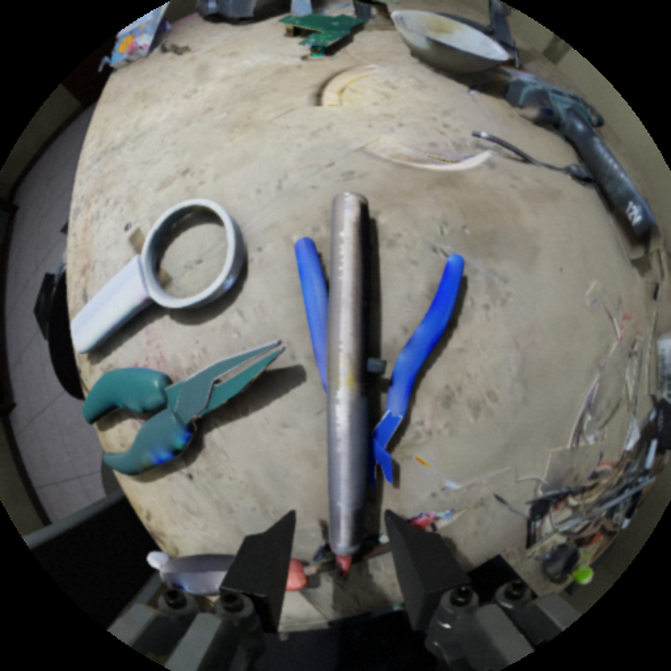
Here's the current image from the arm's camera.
The blue handled pliers at [446, 307] is how far from the camera in cm? Format: JSON
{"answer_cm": 11.0}

Check whether the long grey rod at [346, 438] lies at a greater depth than the white magnifier at [184, 239]. Format: JSON
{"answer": false}

Depth comparison between the green handled needle nose pliers at [130, 395] and the cordless drill at [514, 105]: which is farther? Format: JSON
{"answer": "cordless drill"}

